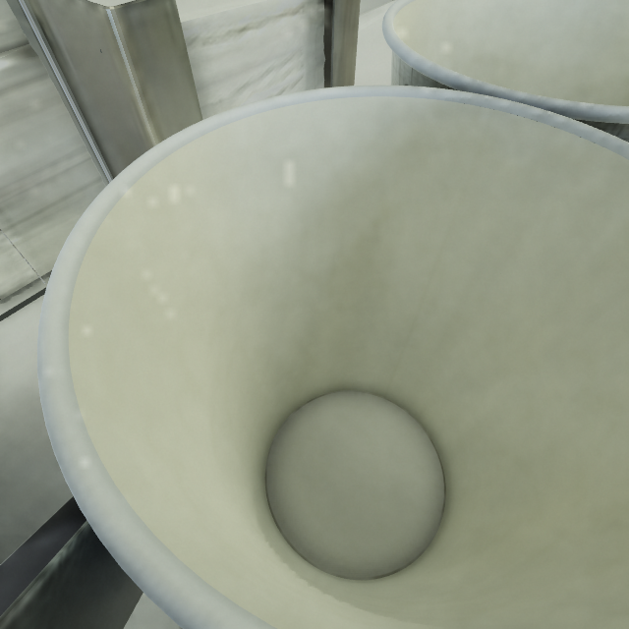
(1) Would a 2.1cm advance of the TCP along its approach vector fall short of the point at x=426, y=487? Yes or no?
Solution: Yes.
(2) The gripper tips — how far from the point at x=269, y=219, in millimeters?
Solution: 60mm.
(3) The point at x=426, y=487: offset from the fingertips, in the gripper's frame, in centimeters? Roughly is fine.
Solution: 2cm right, 3cm down, 4cm forward.
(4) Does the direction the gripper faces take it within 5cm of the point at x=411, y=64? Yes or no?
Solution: No.
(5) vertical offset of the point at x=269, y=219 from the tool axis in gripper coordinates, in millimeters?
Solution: 54mm up.
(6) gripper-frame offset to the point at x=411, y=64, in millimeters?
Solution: 8mm right, 88mm up, 12mm forward.
